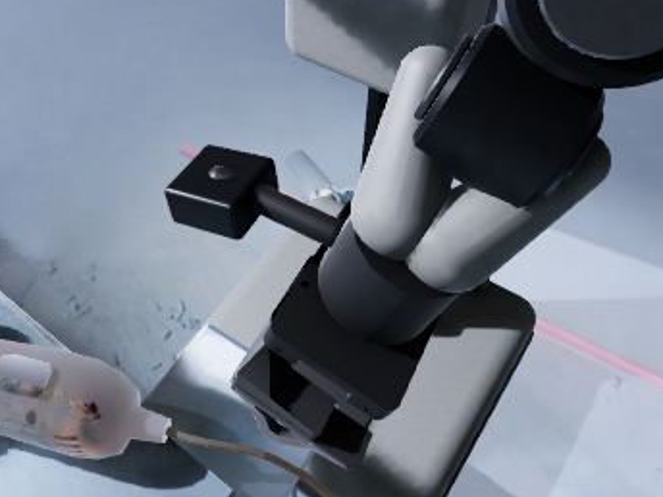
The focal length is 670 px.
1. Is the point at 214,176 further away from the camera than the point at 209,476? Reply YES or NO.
NO
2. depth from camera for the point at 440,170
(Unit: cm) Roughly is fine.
27 centimetres
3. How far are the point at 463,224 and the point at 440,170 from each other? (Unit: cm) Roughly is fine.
2 centimetres
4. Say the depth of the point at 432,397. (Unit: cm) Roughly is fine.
112 centimetres
